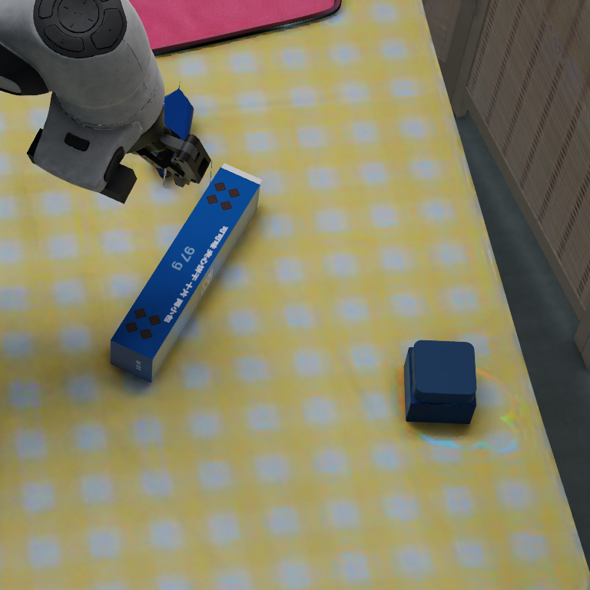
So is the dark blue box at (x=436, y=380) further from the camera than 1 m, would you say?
yes
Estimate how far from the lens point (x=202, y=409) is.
1.83 m from the camera.
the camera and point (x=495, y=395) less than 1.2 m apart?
no
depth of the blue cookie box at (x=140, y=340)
Roughly 1.81 m from the viewpoint.
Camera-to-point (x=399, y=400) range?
The depth is 1.85 m.
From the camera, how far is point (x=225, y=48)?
Close to 2.07 m.
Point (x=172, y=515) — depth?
Estimated at 1.76 m.
